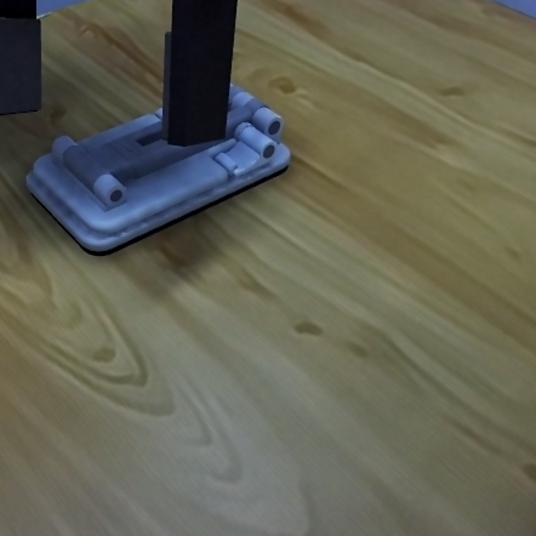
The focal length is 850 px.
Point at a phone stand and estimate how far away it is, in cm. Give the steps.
Pixel: (125, 199)
Opposite edges: (47, 213), (270, 108)
Apparent size = √((270 - 47)² + (213 - 108)²) = 246 px
Actual size ≈ 11.3 cm
Distance from the camera = focal length × actual size / apparent size = 850 × 11.3 / 246 = 39.0 cm
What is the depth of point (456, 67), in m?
0.469
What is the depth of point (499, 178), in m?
0.393
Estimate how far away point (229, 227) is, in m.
0.369
